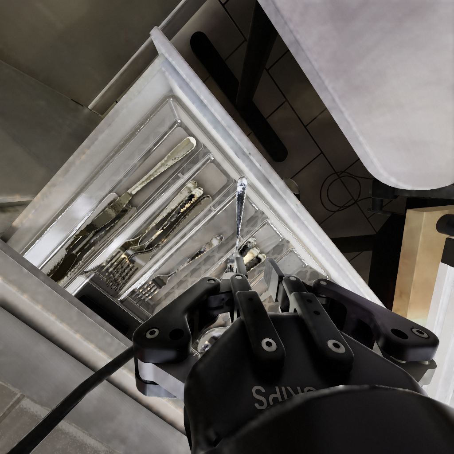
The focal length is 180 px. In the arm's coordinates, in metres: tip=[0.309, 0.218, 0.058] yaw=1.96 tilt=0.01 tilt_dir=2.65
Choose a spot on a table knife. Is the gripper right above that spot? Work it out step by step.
Table knife: at (56, 262)
Where the gripper would land: (239, 231)
Offset right in the picture ≈ -0.283 m
Offset up in the picture ≈ -0.061 m
Picture right, in the arm's axes = (cos(yaw), sin(yaw)) = (cos(1.96), sin(1.96)) = (-0.379, 0.925)
Picture up, in the arm's axes = (-sin(yaw), cos(yaw)) = (-0.925, -0.379)
Move = offset right × picture right + offset up × picture up = -0.283 × (-0.379, 0.925) + (-0.061) × (-0.925, -0.379) = (0.164, -0.239) m
Target = tip + move = (0.309, 0.218) + (0.164, -0.239) = (0.473, -0.021) m
Distance to move = √(0.164² + (-0.239)²) = 0.290 m
Lined up (within 0.02 m)? 0.290 ≥ 0.02, so no
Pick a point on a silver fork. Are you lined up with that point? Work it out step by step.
Silver fork: at (242, 188)
Where the gripper would land: (239, 231)
Offset right in the picture ≈ -0.005 m
Offset up in the picture ≈ 0.069 m
Picture right, in the arm's axes = (cos(yaw), sin(yaw)) = (cos(1.96), sin(1.96)) = (-0.379, 0.925)
Picture up, in the arm's axes = (-sin(yaw), cos(yaw)) = (-0.925, -0.379)
Move = offset right × picture right + offset up × picture up = -0.005 × (-0.379, 0.925) + 0.069 × (-0.925, -0.379) = (-0.062, -0.031) m
Target = tip + move = (0.309, 0.218) + (-0.062, -0.031) = (0.247, 0.187) m
Distance to move = √((-0.062)² + (-0.031)²) = 0.069 m
Lined up (within 0.02 m)? 0.069 ≥ 0.02, so no
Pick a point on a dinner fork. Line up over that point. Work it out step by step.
Dinner fork: at (175, 201)
Where the gripper would land: (239, 231)
Offset right in the picture ≈ -0.100 m
Offset up in the picture ≈ 0.043 m
Picture right, in the arm's axes = (cos(yaw), sin(yaw)) = (cos(1.96), sin(1.96)) = (-0.379, 0.925)
Picture up, in the arm's axes = (-sin(yaw), cos(yaw)) = (-0.925, -0.379)
Move = offset right × picture right + offset up × picture up = -0.100 × (-0.379, 0.925) + 0.043 × (-0.925, -0.379) = (-0.002, -0.109) m
Target = tip + move = (0.309, 0.218) + (-0.002, -0.109) = (0.307, 0.109) m
Distance to move = √((-0.002)² + (-0.109)²) = 0.109 m
Lined up already (within 0.02 m)? 0.109 ≥ 0.02, so no
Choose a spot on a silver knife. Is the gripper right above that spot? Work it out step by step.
Silver knife: at (99, 219)
Where the gripper would land: (239, 231)
Offset right in the picture ≈ -0.211 m
Offset up in the picture ≈ 0.011 m
Picture right, in the arm's axes = (cos(yaw), sin(yaw)) = (cos(1.96), sin(1.96)) = (-0.379, 0.925)
Picture up, in the arm's axes = (-sin(yaw), cos(yaw)) = (-0.925, -0.379)
Move = offset right × picture right + offset up × picture up = -0.211 × (-0.379, 0.925) + 0.011 × (-0.925, -0.379) = (0.070, -0.199) m
Target = tip + move = (0.309, 0.218) + (0.070, -0.199) = (0.379, 0.019) m
Distance to move = √(0.070² + (-0.199)²) = 0.211 m
Lined up (within 0.02 m)? 0.211 ≥ 0.02, so no
